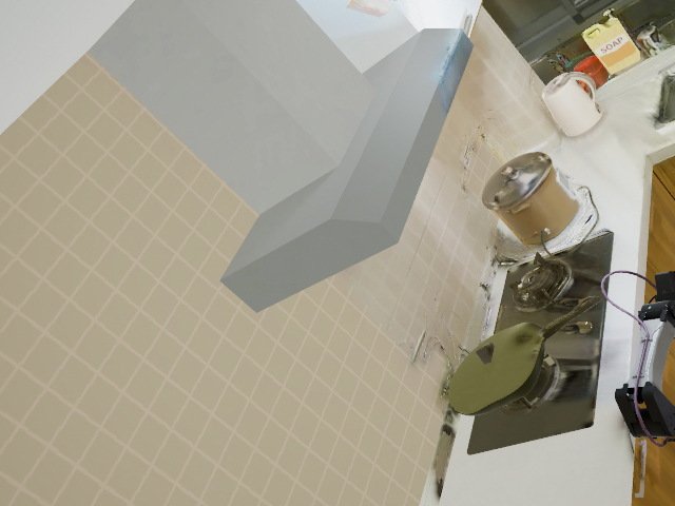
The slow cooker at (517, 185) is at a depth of 287 centimeters.
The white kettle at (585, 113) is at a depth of 324 centimeters.
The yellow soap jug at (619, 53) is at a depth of 332 centimeters.
